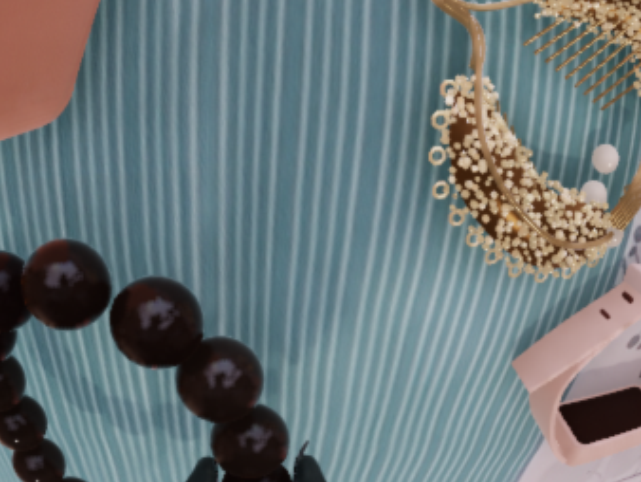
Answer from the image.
Estimate how far from the lens the pink fitness watch located at (624, 422) is. -> 11.7 centimetres
Can you tell me which is farther away, the spot at (19, 80) or the gold hair comb clip located at (509, 190)? -> The gold hair comb clip located at (509, 190)
What is the Euclidean distance between the spot at (573, 338) and the pink fitness watch located at (624, 422)? -> 4.8 centimetres
Tell me whether the spot at (558, 228) is closer to the camera than the spot at (44, 25). Yes or no? -> No
What's the spatial distance between the gold hair comb clip located at (509, 190) and the black bead bracelet located at (243, 437)? -> 6.8 centimetres
Do you think the spot at (573, 338) or the spot at (539, 222) is closer to the camera? -> The spot at (539, 222)
How much distance separates the camera from the black bead bracelet located at (243, 437)? -> 7.3 centimetres
What's the distance from my viewpoint to the spot at (486, 169)? -> 8.2 centimetres
